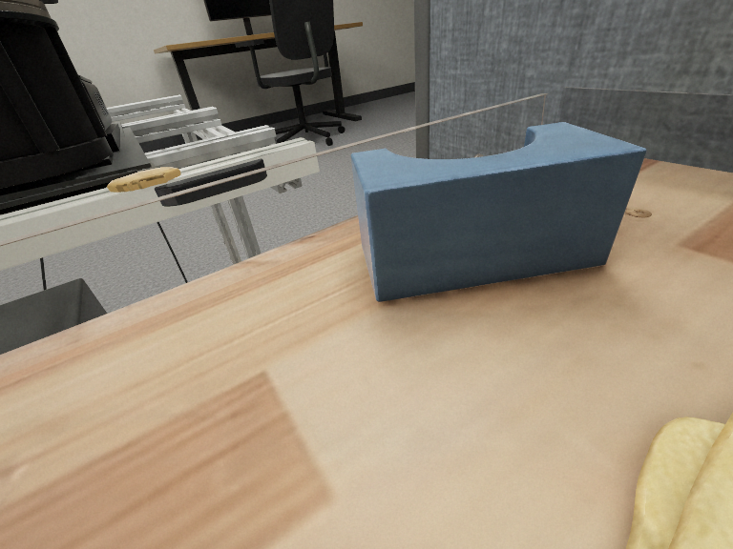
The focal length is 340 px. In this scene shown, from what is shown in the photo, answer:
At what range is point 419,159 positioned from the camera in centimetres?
8.3

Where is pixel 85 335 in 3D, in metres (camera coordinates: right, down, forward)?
(-0.074, 0.016, 0.089)

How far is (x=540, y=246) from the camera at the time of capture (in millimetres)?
84

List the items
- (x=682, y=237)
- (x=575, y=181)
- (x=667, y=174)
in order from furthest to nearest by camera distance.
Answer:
(x=667, y=174) > (x=682, y=237) > (x=575, y=181)

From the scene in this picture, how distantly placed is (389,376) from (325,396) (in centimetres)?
1.3

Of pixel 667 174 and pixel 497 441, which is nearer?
pixel 497 441

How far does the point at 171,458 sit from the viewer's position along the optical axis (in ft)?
0.19

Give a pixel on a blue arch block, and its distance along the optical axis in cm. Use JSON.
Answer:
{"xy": [580, 210], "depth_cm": 8.0}

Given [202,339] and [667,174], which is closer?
[202,339]

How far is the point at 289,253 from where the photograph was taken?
0.11 metres

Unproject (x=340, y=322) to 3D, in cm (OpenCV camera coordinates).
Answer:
(-0.7, 1.2, 8.4)

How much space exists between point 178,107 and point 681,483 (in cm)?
74.0

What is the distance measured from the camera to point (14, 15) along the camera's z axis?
16.0 centimetres

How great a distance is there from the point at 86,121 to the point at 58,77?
2.4 cm

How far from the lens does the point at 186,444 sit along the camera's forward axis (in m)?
0.06

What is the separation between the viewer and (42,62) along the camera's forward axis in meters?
0.18

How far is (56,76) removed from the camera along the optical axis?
7.29 inches

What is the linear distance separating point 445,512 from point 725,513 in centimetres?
3.1
